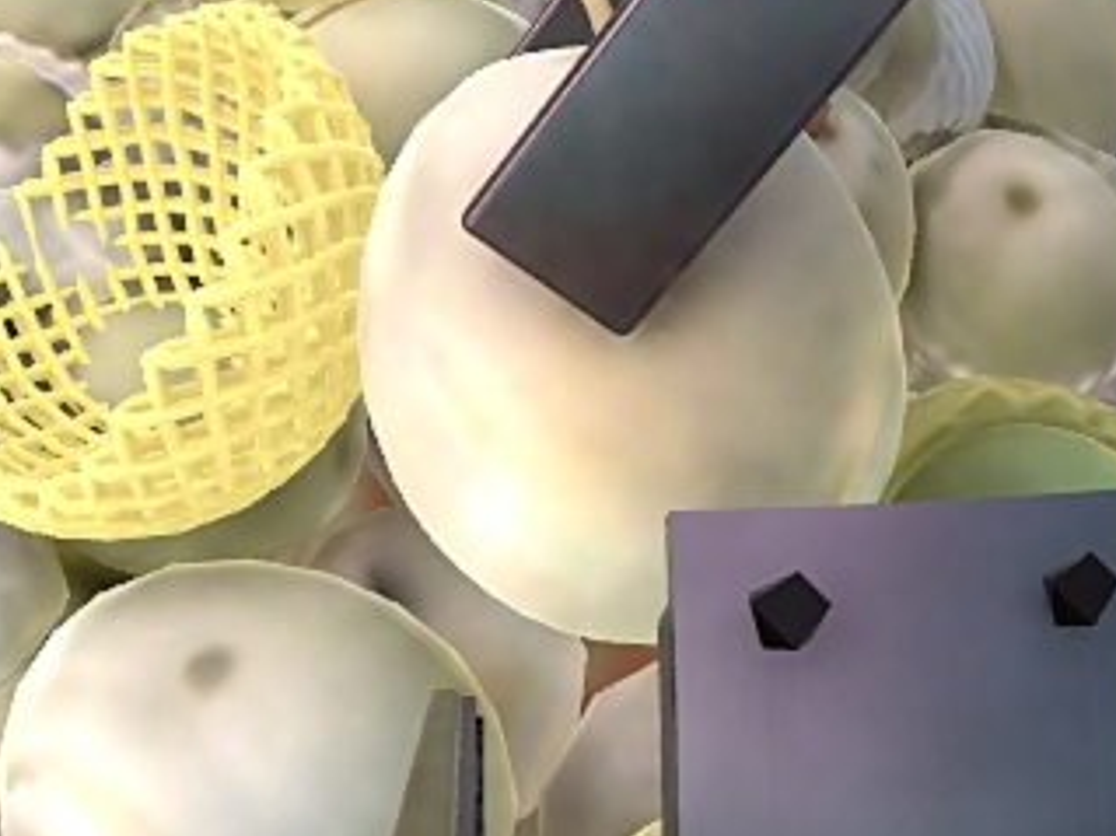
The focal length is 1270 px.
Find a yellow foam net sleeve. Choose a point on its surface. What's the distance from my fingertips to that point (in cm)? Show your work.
Where the fingertips would meet: at (650, 773), depth ≈ 16.1 cm
Yellow foam net sleeve: at (134, 473), depth ≈ 19.8 cm
Ahead = object depth - fingertip depth = 19.8 - 16.1 = 3.7 cm
Right of the fingertips ≈ -8.0 cm
Down from the fingertips ≈ -3.4 cm
Straight-line distance = sqrt(ahead^2 + right^2 + down^2) = sqrt(3.7^2 + (-8.0)^2 + (-3.4)^2) = 9.4 cm
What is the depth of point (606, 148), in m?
0.15
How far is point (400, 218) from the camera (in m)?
0.19
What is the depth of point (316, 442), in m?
0.23
